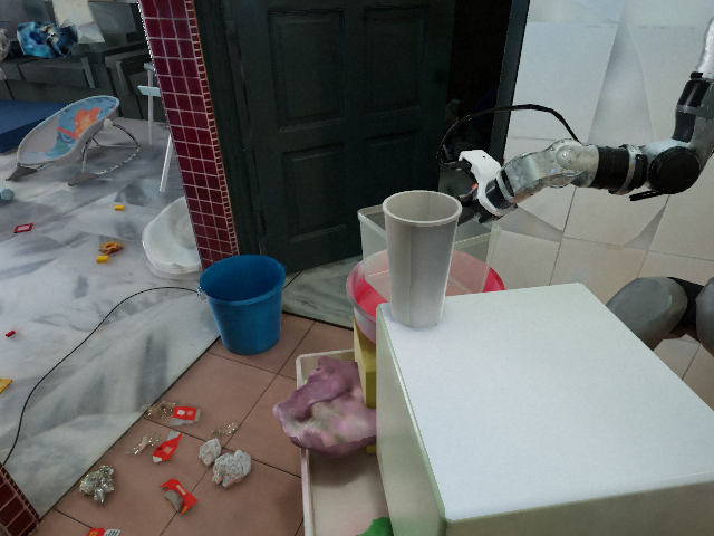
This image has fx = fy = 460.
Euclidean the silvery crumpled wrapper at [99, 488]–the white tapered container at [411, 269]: 1106 mm
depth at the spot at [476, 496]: 378 mm
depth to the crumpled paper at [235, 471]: 1179 mm
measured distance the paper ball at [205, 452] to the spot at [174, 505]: 148 mm
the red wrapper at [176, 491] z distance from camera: 1161 mm
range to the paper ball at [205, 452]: 1240 mm
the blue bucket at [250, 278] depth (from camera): 1678 mm
